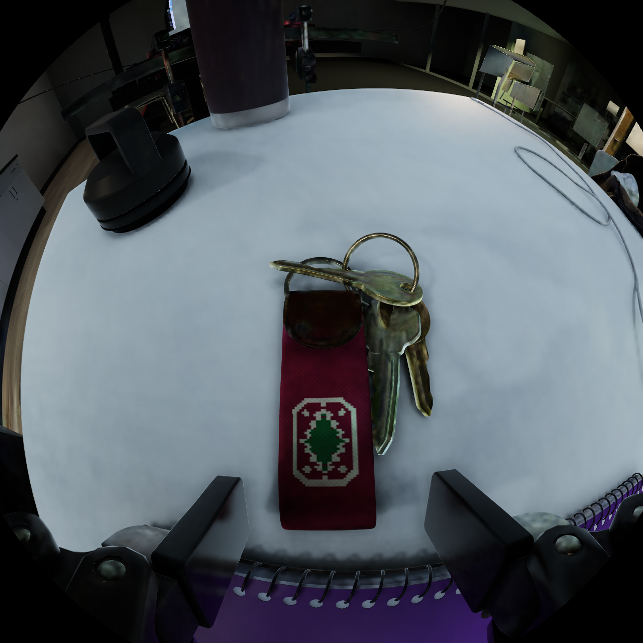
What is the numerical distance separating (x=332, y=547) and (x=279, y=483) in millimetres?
32

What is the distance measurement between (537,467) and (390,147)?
22.2cm

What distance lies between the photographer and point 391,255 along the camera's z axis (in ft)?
0.369

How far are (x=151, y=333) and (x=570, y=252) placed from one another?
26.6 cm

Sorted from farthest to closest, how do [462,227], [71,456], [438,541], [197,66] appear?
[197,66] > [462,227] > [71,456] > [438,541]

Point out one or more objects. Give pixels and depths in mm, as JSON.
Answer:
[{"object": "dark purple water bottle", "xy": [242, 79], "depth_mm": 145}, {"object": "keys", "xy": [322, 360], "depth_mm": 81}, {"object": "white cable", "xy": [583, 210], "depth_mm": 149}]

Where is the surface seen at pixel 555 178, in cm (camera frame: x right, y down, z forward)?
(27.6, -16.9, 17.9)

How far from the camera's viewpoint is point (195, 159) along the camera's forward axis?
0.540 feet

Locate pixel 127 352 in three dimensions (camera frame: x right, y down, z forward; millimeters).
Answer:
(-86, 14, 92)

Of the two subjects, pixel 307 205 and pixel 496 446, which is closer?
pixel 496 446

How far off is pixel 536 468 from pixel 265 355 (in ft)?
0.398

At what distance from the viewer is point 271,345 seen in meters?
0.093

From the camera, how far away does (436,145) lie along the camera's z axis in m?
0.174

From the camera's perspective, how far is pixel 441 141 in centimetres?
18.0

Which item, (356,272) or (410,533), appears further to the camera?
(356,272)

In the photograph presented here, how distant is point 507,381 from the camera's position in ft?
0.278

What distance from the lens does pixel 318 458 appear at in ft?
0.217

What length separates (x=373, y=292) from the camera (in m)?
0.085
